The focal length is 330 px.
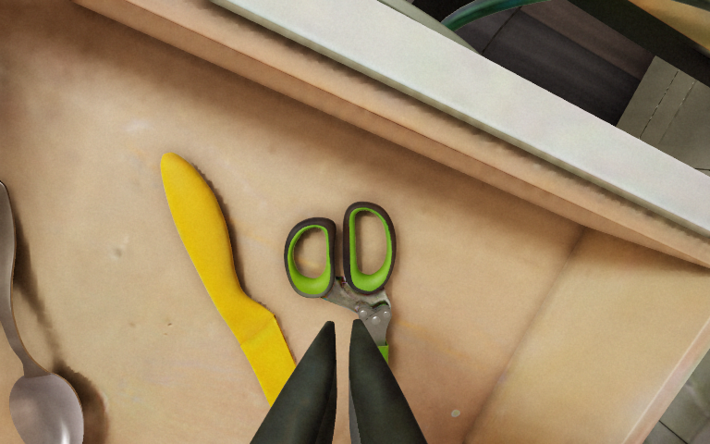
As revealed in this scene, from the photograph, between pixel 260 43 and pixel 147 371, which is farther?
pixel 147 371

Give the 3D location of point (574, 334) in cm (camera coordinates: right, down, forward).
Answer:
(15.5, 7.9, 23.2)

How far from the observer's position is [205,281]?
0.216 metres

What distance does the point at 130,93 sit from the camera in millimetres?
196

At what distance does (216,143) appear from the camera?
0.683 ft

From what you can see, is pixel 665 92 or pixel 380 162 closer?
pixel 380 162

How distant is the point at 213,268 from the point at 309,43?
0.516ft

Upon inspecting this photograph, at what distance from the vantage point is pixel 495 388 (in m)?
0.282

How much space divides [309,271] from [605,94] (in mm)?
1181

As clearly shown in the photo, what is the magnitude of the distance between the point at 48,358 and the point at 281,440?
267 mm

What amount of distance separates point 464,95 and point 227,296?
18.8cm

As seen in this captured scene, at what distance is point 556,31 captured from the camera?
93.5 cm

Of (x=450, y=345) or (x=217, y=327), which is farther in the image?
(x=450, y=345)

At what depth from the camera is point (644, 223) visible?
148 millimetres

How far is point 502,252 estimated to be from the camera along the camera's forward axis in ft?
0.824

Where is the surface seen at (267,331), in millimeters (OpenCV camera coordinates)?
(-63, 80, 239)

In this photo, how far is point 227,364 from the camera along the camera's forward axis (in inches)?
9.81
